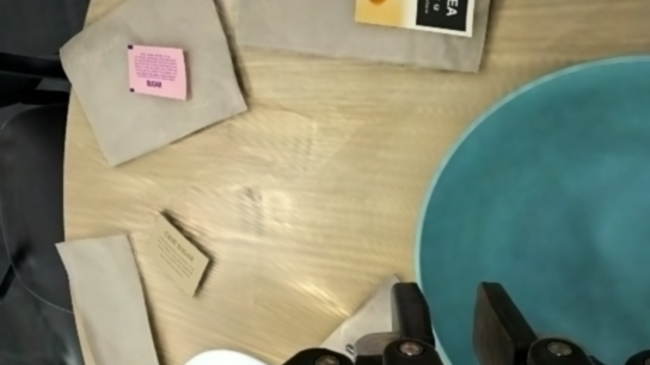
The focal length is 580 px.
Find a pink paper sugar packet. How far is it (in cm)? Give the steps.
Location: (164, 69)
Endpoints: (157, 46), (157, 95)
Span in pixels = 95 - 46 = 49 px
Actual span ≈ 3.4 cm
Depth = focal length · actual span / span in pixels = 580 · 3.4 / 49 = 40.2 cm
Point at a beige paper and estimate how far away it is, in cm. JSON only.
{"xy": [109, 260], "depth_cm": 51.4}
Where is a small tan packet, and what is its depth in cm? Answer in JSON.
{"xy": [188, 274], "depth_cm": 45.8}
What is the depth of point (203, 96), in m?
0.398
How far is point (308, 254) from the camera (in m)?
0.392
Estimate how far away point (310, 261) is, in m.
0.393
